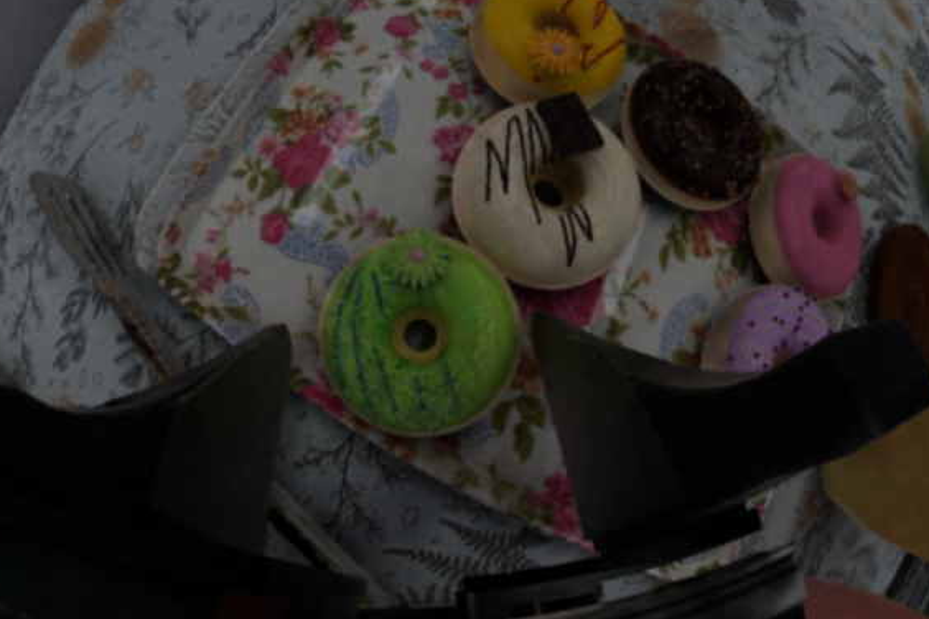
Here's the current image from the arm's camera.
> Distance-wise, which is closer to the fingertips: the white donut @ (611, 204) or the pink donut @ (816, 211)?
the white donut
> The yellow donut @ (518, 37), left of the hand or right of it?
right
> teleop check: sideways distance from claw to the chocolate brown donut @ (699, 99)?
right by 12.5 cm
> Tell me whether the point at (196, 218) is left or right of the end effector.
left
